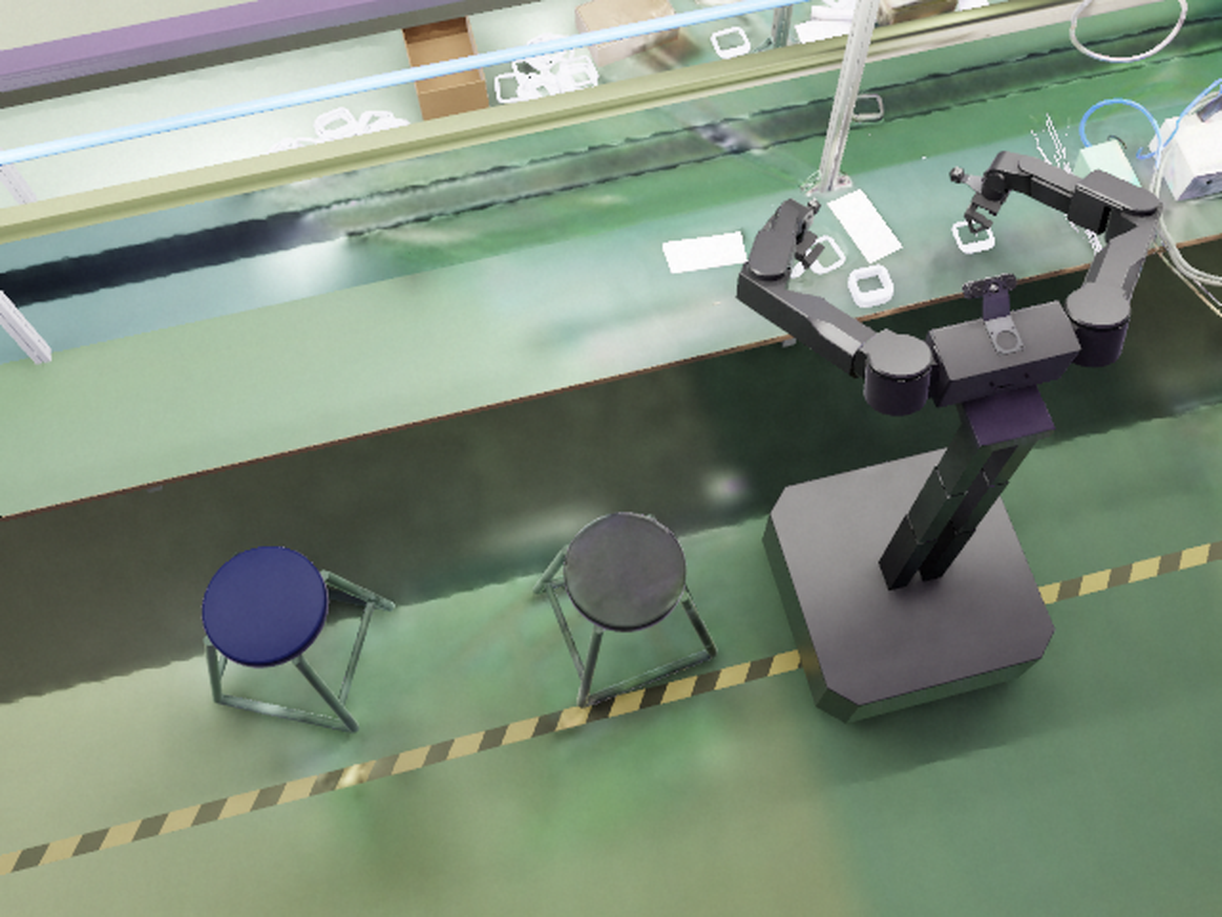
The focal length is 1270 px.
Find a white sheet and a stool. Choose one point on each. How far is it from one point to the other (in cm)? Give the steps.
White sheet: at (692, 258), depth ≈ 304.1 cm
Stool: at (621, 560), depth ≈ 307.3 cm
Offset in the image plane ≈ 74.2 cm
Depth offset = 307.3 − 304.1 = 3.2 cm
Distance = √(offset in the image plane² + depth offset²) = √(74.2² + 3.2²) = 74.3 cm
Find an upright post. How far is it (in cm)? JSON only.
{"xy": [839, 123], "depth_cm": 287.7}
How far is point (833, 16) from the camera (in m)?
3.32
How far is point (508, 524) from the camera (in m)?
3.60
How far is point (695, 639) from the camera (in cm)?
346.7
